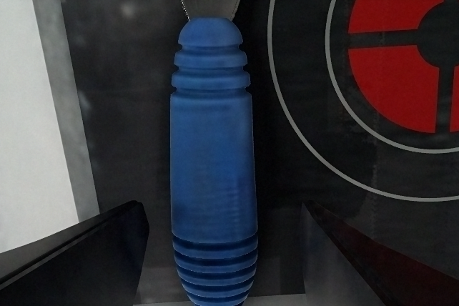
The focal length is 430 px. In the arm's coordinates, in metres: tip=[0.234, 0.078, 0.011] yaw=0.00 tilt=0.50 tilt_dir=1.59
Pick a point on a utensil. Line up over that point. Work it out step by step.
Utensil: at (213, 120)
Spot straight below the gripper: (225, 201)
Error right in the picture ≈ -0.001 m
Error up in the picture ≈ 0.024 m
Picture right, in the arm's axes = (cos(yaw), sin(yaw)) = (cos(0.00), sin(0.00)) = (1.000, 0.000)
Picture up, in the arm's axes = (-sin(yaw), cos(yaw)) = (0.000, 1.000)
Move = error right * picture right + error up * picture up = -0.001 * (1.000, 0.000) + 0.024 * (0.000, 1.000) = (-0.001, 0.024) m
New position = tip + move = (0.234, 0.078) + (-0.001, 0.024) = (0.233, 0.102) m
Length of the move = sqrt((-0.001)^2 + 0.024^2) = 0.024 m
Lined up before the move (within 0.02 m)? 0.024 >= 0.02, so no
